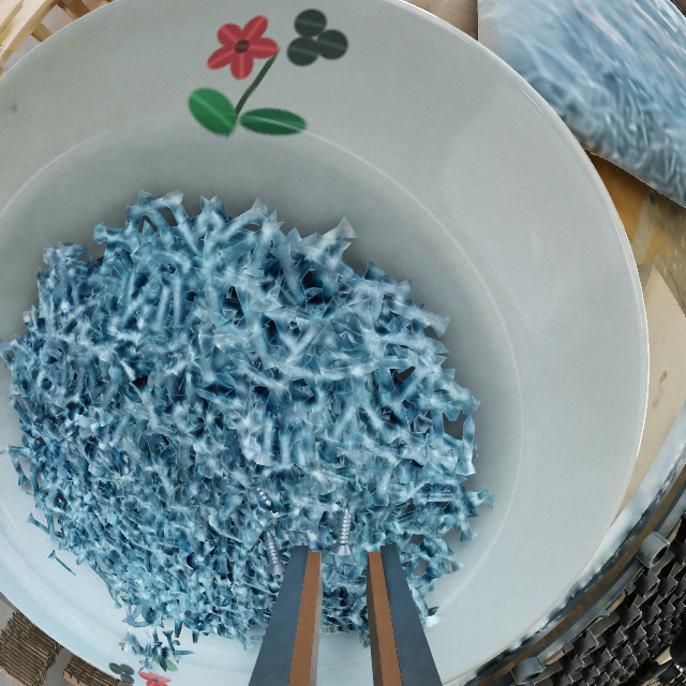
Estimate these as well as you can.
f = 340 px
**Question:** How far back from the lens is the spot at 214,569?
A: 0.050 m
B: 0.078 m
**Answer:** B

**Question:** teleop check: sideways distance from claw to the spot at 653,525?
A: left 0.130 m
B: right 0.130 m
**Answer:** B

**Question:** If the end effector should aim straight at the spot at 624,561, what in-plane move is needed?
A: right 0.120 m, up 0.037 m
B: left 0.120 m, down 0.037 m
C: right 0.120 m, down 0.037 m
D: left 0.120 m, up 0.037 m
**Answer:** C

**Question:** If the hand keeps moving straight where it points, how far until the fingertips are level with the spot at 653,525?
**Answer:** 0.012 m.

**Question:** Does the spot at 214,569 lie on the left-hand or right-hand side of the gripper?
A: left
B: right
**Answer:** A

